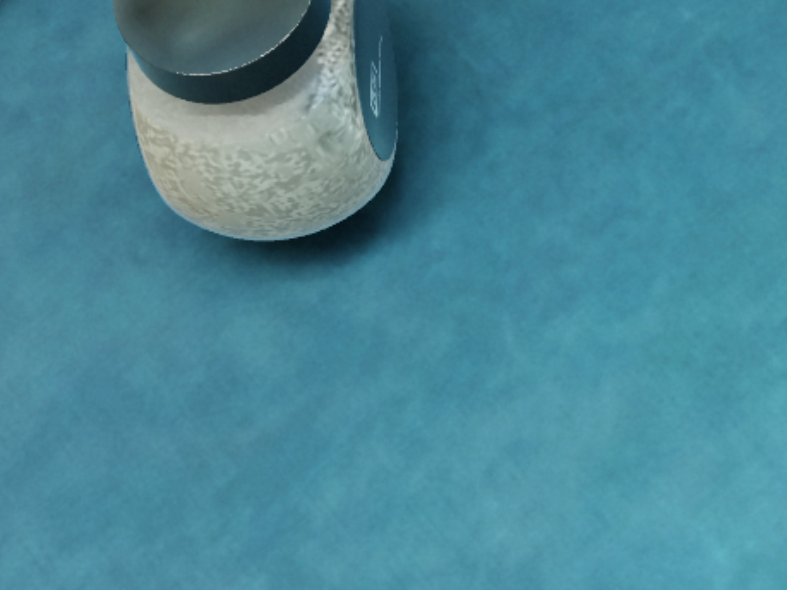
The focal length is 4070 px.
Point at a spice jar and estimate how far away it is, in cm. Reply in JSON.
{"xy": [340, 103], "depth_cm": 122.1}
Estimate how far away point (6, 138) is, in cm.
132.9
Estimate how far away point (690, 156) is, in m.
1.25
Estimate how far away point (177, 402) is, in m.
1.26
